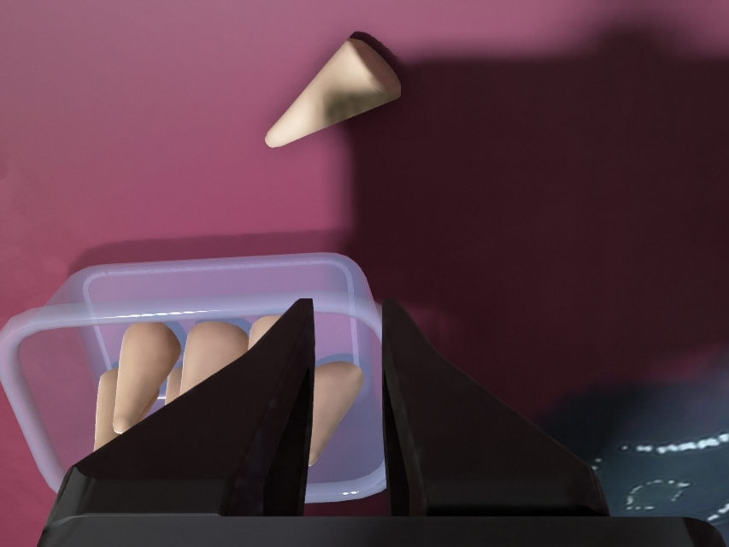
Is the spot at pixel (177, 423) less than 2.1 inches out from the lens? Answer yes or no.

No

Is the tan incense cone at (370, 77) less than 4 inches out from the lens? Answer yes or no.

No

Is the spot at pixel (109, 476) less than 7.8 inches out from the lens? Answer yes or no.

Yes

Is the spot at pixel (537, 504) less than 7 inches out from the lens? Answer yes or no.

Yes

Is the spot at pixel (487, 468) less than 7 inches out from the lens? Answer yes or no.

Yes

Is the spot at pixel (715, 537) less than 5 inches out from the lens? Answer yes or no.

Yes

